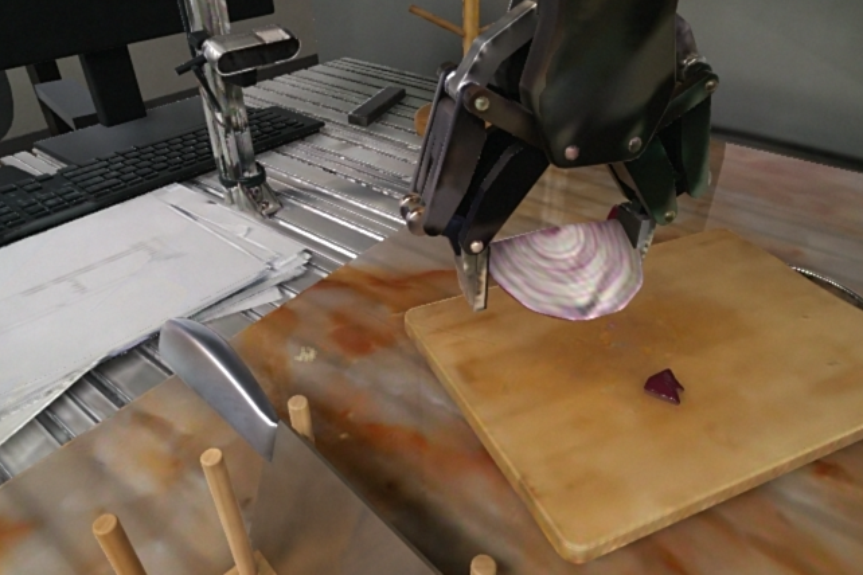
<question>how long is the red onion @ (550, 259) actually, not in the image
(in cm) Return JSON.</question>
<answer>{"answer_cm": 7}</answer>
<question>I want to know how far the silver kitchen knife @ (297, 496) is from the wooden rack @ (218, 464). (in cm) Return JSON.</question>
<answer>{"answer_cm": 5}</answer>
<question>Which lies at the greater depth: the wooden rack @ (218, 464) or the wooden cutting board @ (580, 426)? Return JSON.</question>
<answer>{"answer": "wooden cutting board"}</answer>
